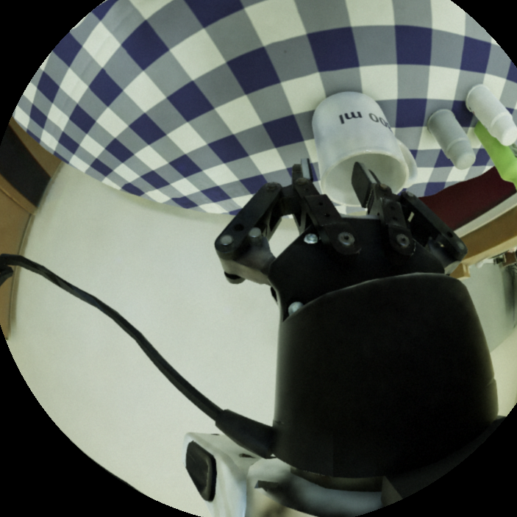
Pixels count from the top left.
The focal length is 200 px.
(1) Exercise: find the lateral displacement from the fingertips to the grey shaker seen at x=441, y=122.
Solution: Should be 0.139 meters right.
(2) Along the direction of approach, how far does the green bottle seen at x=480, y=132 lie ahead of the tips?
Solution: The green bottle seen at x=480, y=132 is 0.056 meters ahead.
(3) How far apart sideways are the gripper tips and the spot at x=288, y=15, and in what direction?
Solution: It's 0.038 meters left.
(4) how far the spot at x=234, y=44 from gripper fingers
Solution: I estimate 0.148 meters.
(5) How far should the hand move laterally to line up with the green bottle seen at x=480, y=132?
Solution: Around 0.218 meters right.
(6) Figure out whether the spot at x=262, y=307 lies left or right of the hand.
Solution: Confirmed: left.
